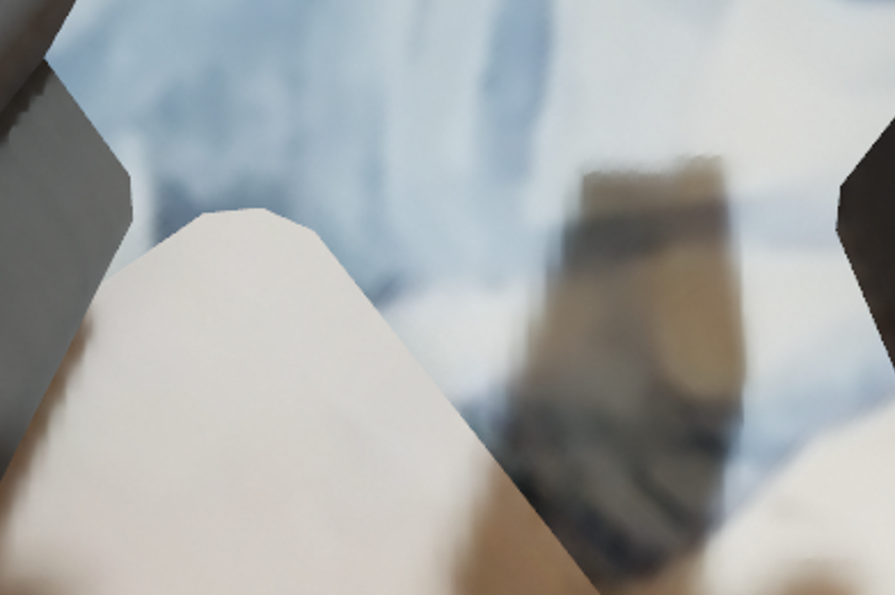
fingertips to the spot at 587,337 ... right by 0.3 inches, down by 1.3 inches, forward by 1.5 inches
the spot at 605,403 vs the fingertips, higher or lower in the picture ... lower
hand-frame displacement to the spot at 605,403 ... right by 0.4 inches, down by 1.5 inches, forward by 1.4 inches
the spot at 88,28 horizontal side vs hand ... left
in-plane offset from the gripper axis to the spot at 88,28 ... left by 1.3 inches, down by 0.4 inches
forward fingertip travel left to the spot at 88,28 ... 1.8 inches
